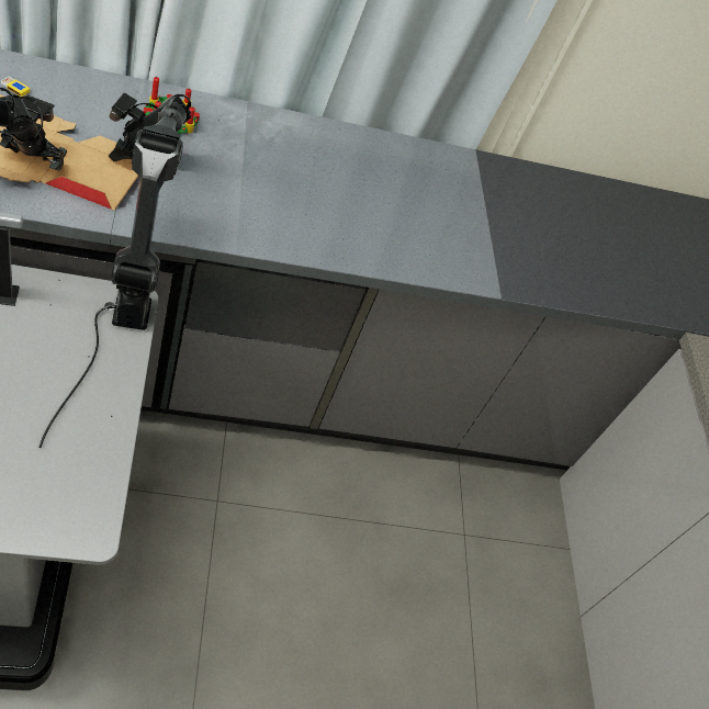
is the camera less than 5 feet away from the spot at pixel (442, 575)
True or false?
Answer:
false
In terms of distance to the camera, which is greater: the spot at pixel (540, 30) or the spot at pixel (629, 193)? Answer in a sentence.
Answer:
In terms of distance to the camera, between the spot at pixel (540, 30) and the spot at pixel (629, 193) the larger belongs to the spot at pixel (629, 193).
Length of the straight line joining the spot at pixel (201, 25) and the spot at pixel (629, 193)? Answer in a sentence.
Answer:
Going straight from the spot at pixel (201, 25) to the spot at pixel (629, 193) covers 4.5 feet.
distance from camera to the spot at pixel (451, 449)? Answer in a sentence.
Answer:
From where the picture was taken, the spot at pixel (451, 449) is about 9.6 feet away.
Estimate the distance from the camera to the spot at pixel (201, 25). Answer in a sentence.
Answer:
Along the camera's viewing axis, the spot at pixel (201, 25) is 7.9 feet out.
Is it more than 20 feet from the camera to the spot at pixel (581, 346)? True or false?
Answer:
false
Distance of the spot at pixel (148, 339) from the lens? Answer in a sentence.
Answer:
Seen from the camera, the spot at pixel (148, 339) lies at a depth of 6.7 feet.
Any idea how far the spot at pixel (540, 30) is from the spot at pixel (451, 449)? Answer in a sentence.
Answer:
In the real scene, the spot at pixel (540, 30) and the spot at pixel (451, 449) are separated by 4.3 feet, point to point.
